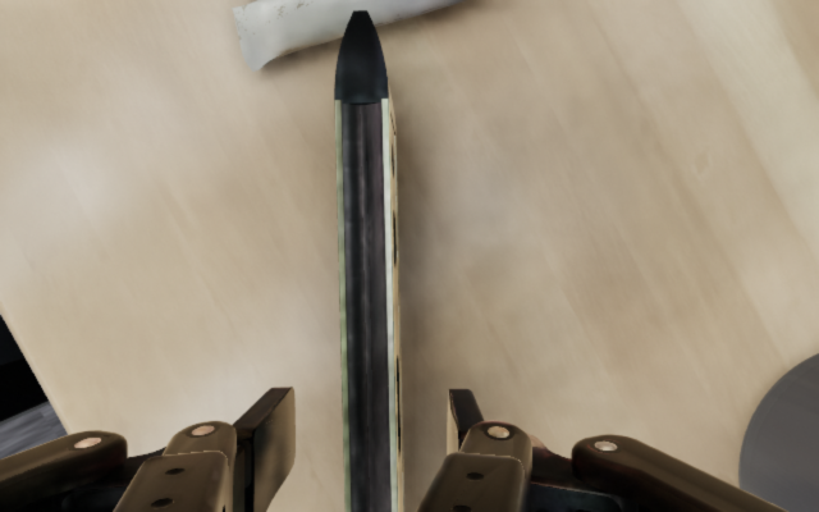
Distance of the point at x=723, y=283 from the lens in cm? Number only. Answer: 17.2
How far vertically does the point at x=21, y=129 sit from the gripper's forward line, in the gripper's own frame in cm? Number only. Positive means up. Answer: 9.2
How far apart sideways are the gripper tips and the point at x=21, y=129, and in what direction in cm? Number only. Positive means right. Answer: -12.6
Determine the lateral and vertical displacement of the end effector required to align it with the point at x=175, y=118 in the end effector's frame. Give it in cm. Number only. Count right and up as positive. Answer: [-7.0, 9.6]
